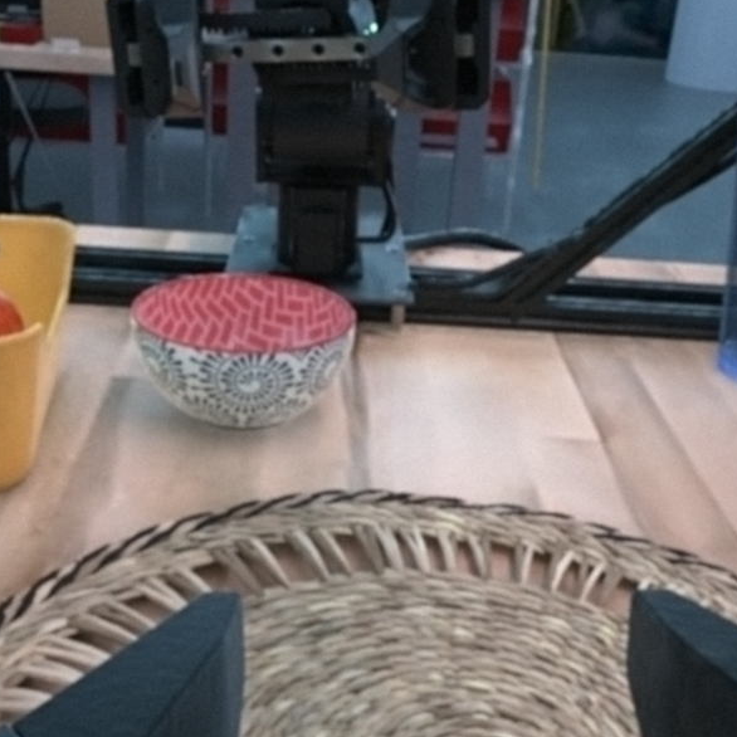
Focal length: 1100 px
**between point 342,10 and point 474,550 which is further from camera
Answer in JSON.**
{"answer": "point 342,10"}

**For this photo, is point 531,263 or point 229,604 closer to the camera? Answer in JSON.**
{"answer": "point 229,604"}

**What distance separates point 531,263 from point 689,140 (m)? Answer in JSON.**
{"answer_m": 0.129}

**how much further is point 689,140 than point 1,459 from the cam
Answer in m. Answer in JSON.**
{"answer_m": 0.223}

